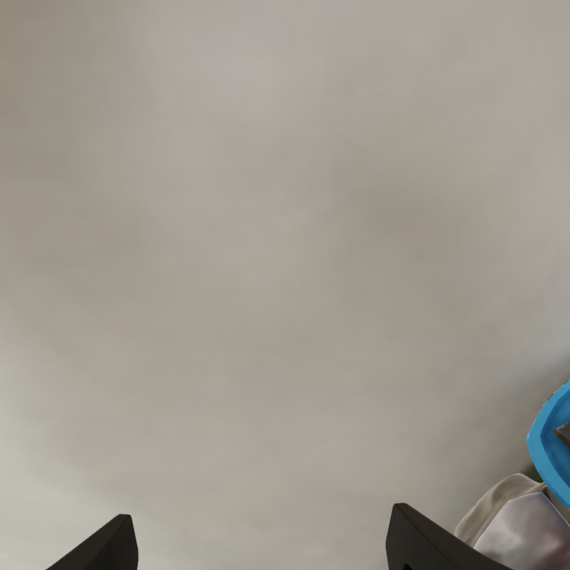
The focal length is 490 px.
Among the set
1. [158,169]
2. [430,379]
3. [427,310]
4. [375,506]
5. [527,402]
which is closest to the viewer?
[158,169]

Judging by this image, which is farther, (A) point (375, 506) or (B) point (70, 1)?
(A) point (375, 506)

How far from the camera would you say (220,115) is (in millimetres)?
174

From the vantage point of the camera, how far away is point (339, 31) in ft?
0.523

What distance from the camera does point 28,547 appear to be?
1.268 feet

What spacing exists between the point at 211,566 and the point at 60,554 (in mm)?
160

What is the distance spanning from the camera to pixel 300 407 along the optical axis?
0.955ft

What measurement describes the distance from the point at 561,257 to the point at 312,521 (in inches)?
12.12

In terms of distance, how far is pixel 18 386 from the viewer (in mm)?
244

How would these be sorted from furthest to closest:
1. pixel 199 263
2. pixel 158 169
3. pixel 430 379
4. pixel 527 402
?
pixel 527 402 > pixel 430 379 > pixel 199 263 > pixel 158 169

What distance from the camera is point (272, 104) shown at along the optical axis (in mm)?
174

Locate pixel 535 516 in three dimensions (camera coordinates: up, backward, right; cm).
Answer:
(-13.3, -24.6, 15.2)

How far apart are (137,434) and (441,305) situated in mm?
195

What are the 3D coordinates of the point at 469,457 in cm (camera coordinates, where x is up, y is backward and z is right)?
(-13.9, -37.1, 15.5)

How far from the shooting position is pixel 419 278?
0.782 feet

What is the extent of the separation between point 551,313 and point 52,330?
28.1 centimetres

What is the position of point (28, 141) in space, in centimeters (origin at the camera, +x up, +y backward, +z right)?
(5.7, -16.5, -9.6)

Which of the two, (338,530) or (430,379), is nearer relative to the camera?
(430,379)

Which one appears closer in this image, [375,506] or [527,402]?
[527,402]

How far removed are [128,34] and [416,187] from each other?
0.129 m

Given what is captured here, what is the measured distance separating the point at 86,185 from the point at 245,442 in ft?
0.646

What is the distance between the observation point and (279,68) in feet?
0.544

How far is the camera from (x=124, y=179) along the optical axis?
0.601 feet
